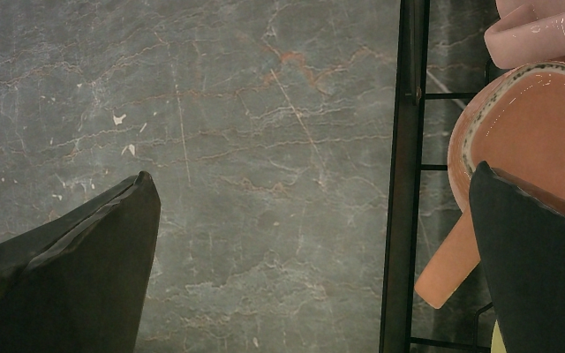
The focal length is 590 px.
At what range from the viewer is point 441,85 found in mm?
331

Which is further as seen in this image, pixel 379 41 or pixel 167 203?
pixel 167 203

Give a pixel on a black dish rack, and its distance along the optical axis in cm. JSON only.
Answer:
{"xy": [399, 205], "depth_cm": 27.4}

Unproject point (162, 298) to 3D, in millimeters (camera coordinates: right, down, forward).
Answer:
(-80, 82, 394)

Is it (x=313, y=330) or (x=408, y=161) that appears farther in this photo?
(x=313, y=330)

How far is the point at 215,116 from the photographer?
388mm

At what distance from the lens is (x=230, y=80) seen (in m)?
0.385

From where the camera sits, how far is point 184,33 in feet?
1.320

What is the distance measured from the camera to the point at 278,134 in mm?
369

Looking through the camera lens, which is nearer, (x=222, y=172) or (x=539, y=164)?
(x=539, y=164)

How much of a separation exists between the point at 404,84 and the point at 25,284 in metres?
0.216

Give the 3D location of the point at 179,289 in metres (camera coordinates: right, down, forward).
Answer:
(-0.068, 0.075, 0.390)

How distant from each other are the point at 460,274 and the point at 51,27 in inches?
14.50

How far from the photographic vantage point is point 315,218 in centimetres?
35.5

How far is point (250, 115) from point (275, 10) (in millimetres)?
69

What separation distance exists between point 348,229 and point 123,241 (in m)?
0.233

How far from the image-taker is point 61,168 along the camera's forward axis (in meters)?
0.438

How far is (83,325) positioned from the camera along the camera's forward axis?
105 mm
